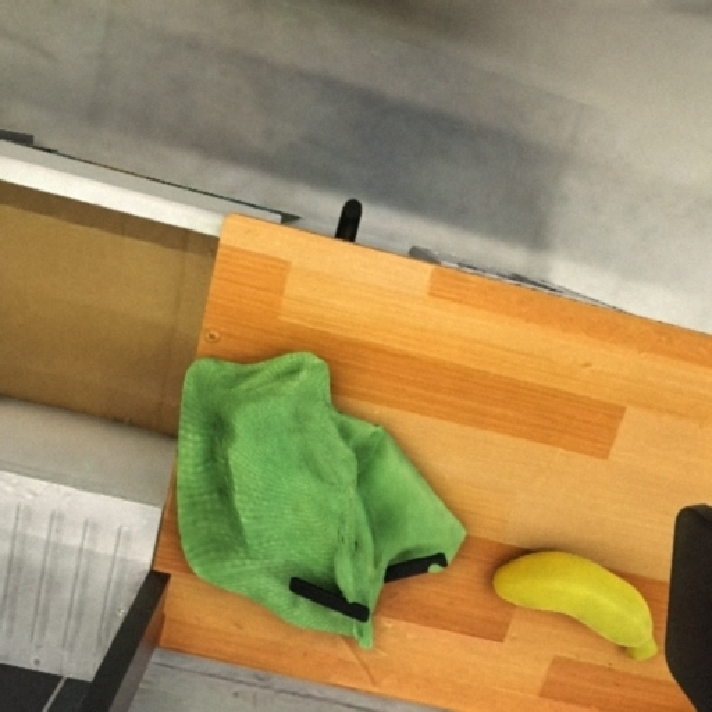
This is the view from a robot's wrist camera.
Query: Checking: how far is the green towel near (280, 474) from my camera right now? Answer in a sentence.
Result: I'd say 31.6 cm.
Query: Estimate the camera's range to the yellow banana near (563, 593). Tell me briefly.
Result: 33.3 cm from the camera.
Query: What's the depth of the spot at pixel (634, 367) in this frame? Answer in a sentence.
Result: The camera is 33.8 cm from the spot at pixel (634, 367).
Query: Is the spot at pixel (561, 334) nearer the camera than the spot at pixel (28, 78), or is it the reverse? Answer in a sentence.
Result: I'd say the spot at pixel (561, 334).
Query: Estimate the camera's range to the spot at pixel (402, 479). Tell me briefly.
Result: 34.1 cm or so.
